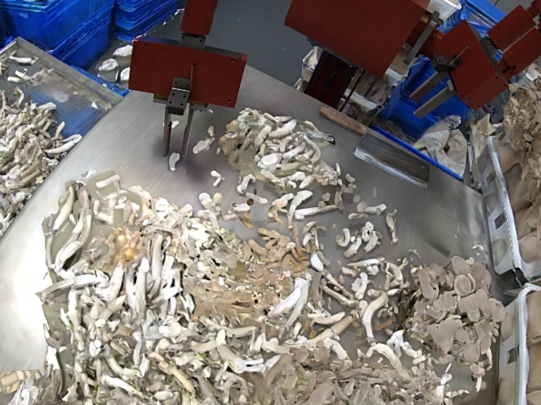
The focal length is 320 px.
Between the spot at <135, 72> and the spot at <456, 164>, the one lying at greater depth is the spot at <456, 164>.
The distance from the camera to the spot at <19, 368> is 30 cm.
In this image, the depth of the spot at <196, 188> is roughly 52 cm.
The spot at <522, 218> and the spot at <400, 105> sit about 142 cm from each other.
